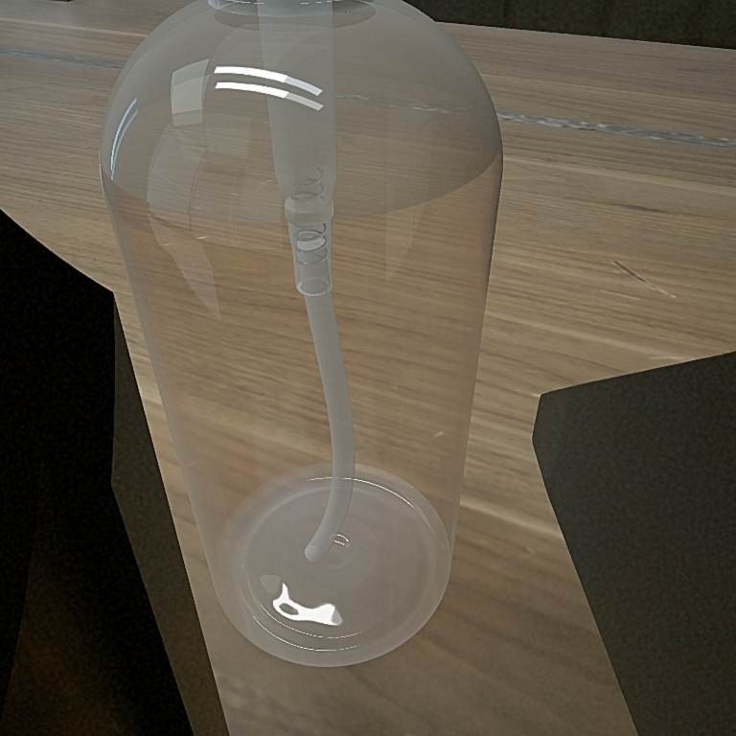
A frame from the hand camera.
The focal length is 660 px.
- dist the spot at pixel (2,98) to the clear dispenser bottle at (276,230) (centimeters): 56
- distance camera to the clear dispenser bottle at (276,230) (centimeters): 9
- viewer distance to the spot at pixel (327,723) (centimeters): 16
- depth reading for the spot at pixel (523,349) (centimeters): 28
